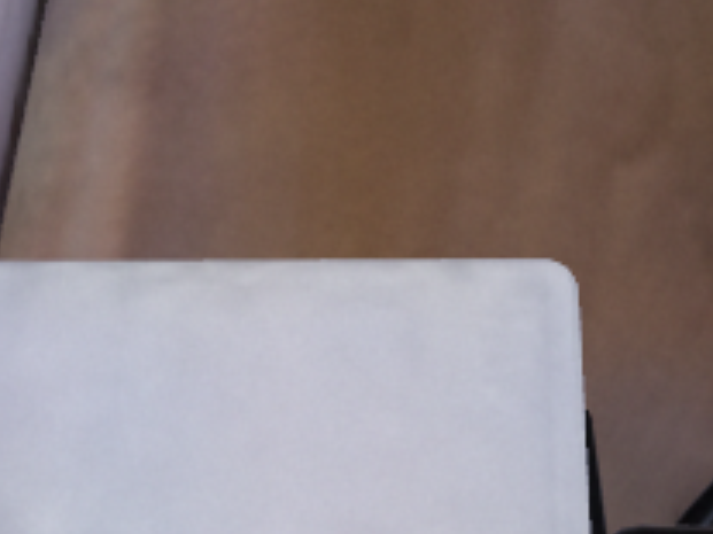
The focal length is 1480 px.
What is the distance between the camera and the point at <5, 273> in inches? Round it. 6 in, roughly.
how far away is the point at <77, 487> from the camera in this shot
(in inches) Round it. The point at <77, 487> sits about 5 in away.
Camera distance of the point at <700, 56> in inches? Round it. Roughly 9 in.
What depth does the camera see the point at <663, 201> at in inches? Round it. I'd estimate 8 in.
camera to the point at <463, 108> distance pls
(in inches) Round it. Its depth is about 9 in.
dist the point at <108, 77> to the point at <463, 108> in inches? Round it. Best guess: 2 in.
